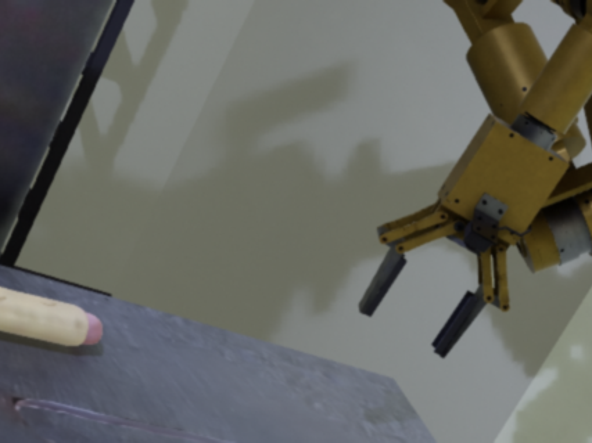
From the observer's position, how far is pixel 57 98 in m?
1.29

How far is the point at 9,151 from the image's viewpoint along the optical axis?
4.253ft

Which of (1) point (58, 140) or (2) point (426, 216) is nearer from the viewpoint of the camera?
(2) point (426, 216)

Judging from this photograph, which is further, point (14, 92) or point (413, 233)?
point (14, 92)

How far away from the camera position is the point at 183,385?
1.18m

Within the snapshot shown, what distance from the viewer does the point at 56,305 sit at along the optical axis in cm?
111.2

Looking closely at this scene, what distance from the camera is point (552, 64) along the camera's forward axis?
108.4cm

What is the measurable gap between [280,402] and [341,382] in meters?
0.14

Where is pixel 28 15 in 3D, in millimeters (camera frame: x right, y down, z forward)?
(-281, -216, 1235)

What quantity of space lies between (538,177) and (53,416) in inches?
19.36

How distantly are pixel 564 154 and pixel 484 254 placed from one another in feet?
0.68

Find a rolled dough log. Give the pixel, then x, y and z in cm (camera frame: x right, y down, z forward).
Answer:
(85, 331), at (-20.0, 10.5, 111.7)

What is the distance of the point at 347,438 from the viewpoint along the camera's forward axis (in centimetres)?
125.0

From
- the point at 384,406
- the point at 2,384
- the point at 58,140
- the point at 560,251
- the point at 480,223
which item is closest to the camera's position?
the point at 2,384

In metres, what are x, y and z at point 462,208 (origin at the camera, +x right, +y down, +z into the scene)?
(0.157, -0.012, 1.112)

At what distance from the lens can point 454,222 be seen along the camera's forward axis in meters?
1.12

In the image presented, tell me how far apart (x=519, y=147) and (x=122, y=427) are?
444 mm

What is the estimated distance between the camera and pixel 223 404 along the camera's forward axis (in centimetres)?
118.5
